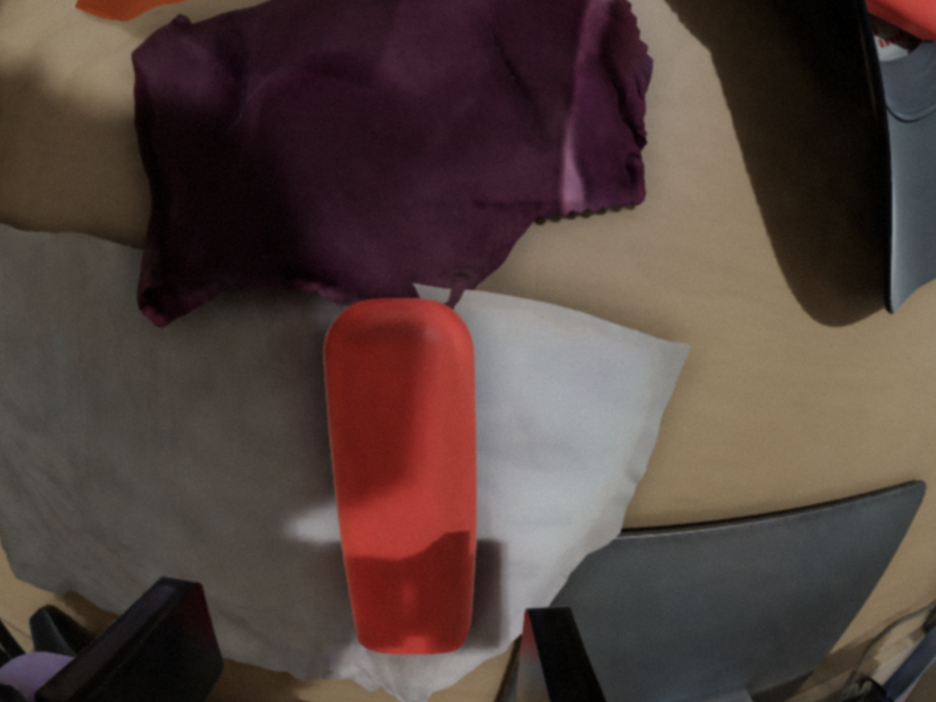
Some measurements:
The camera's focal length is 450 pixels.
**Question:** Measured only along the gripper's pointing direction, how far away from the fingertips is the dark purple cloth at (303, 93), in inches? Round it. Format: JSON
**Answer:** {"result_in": 1}

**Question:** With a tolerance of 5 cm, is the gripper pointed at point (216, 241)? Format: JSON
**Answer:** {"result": false}

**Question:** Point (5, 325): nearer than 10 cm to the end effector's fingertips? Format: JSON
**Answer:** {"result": false}

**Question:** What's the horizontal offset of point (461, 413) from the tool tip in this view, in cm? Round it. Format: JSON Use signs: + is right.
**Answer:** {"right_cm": 2}

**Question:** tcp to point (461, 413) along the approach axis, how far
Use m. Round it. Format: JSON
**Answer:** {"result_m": 0.04}

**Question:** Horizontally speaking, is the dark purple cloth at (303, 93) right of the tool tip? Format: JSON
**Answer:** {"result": false}

